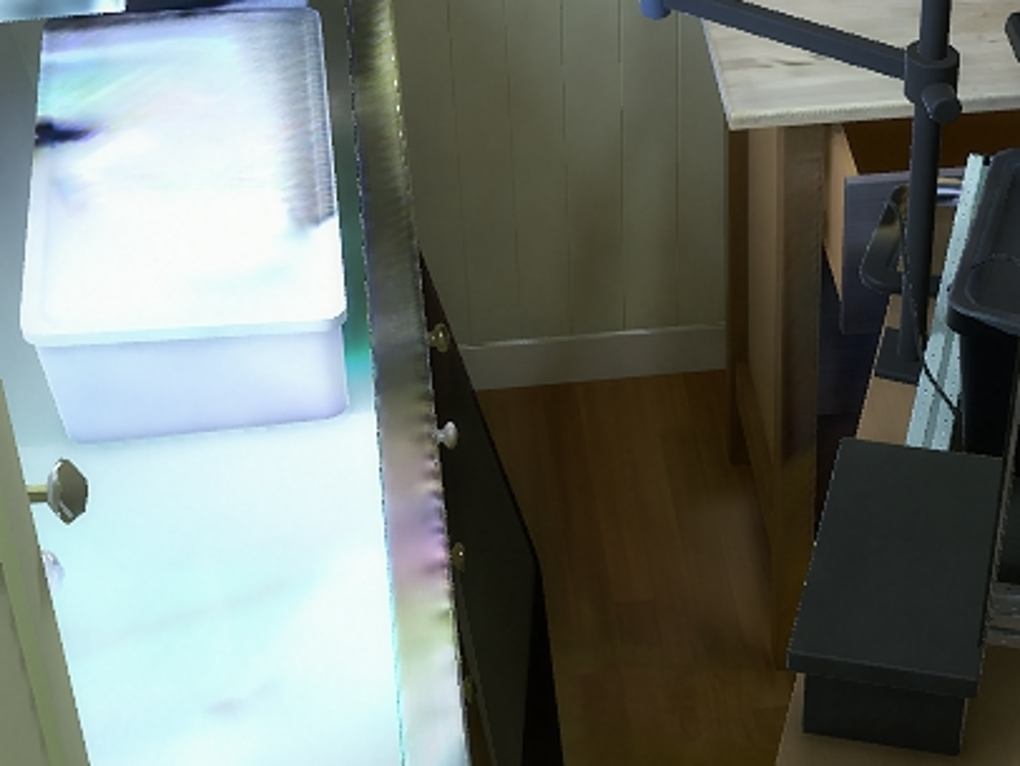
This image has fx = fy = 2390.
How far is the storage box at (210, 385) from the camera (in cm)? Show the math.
Actual size ≈ 27.4 cm
Edge pixels: (52, 396), (346, 376)
Apparent size = √((346 - 52)² + (396 - 376)²) = 295 px
Distance = focal length · actual size / apparent size = 2390 · 27.4 / 295 = 222.0 cm
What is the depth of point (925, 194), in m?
2.22
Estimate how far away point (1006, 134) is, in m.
3.08
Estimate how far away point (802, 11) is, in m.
2.87
